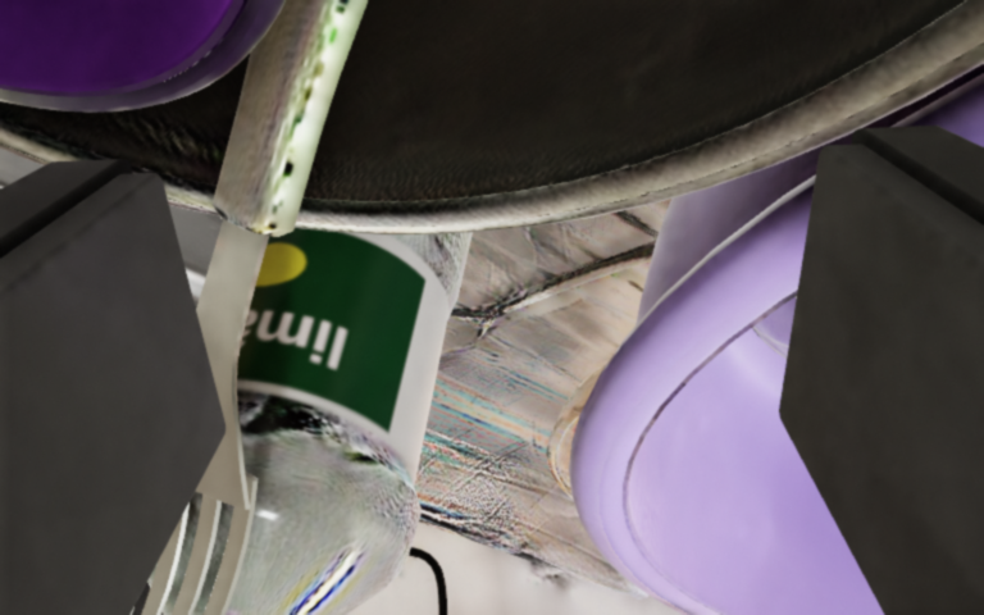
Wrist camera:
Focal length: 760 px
Say whether pixel (902, 69) is less than 6.4 centimeters from the pincer tips. -> Yes.
how much to nudge the hand left or right for pixel (379, 121) -> Left 2 centimeters.
Do the fingers need to come up or go down in the wrist cam's view to aim at pixel (509, 443)? -> Down.
Where along the depth axis is pixel (509, 443), counting from the camera? -> Around 50 centimeters.
